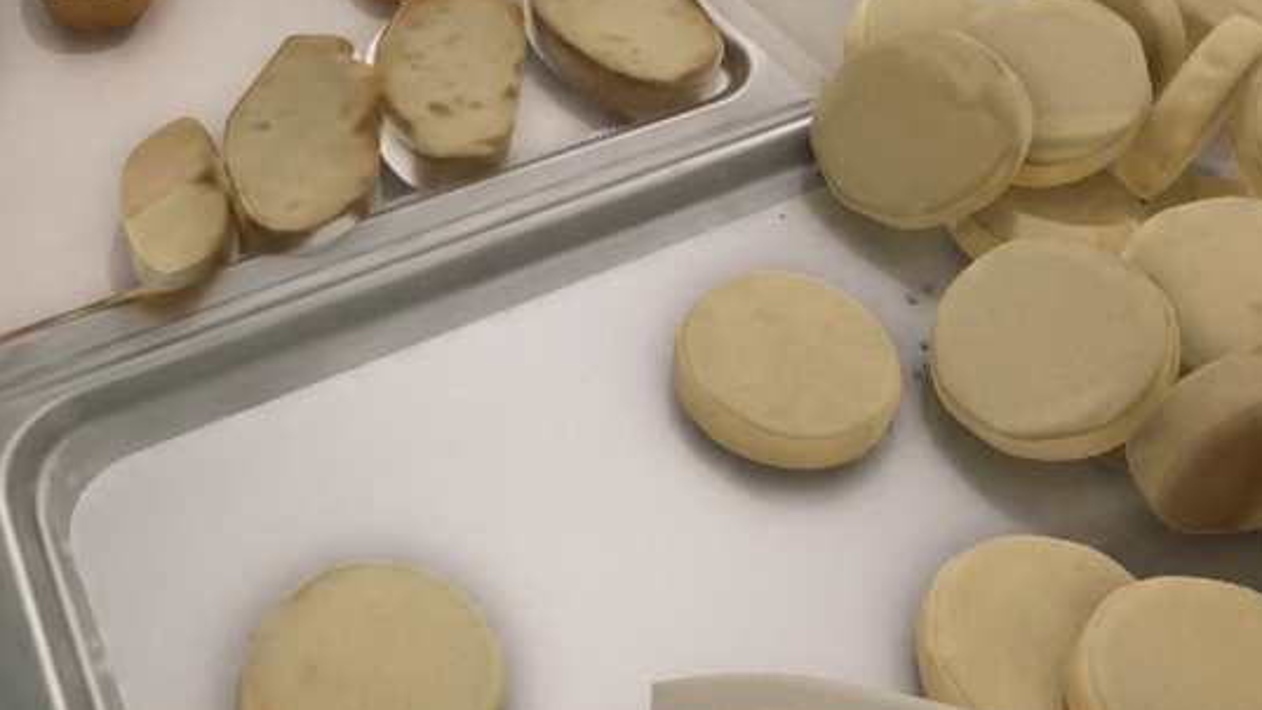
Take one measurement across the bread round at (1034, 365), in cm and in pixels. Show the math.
Real size ~ 5.2 cm
Edges: (975, 434), (1126, 261)
Size in the image = sqrt((1126 - 975)**2 + (434 - 261)**2) = 230 px
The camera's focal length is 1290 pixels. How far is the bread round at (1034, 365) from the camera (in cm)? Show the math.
Distance from the camera = focal length * real size / size in the image = 1290 * 5.2 / 230 = 29.2 cm
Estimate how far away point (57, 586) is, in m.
0.27
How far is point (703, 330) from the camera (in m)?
0.31
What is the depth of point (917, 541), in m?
0.28
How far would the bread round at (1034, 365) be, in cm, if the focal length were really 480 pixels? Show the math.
Distance from the camera = focal length * real size / size in the image = 480 * 5.2 / 230 = 10.9 cm
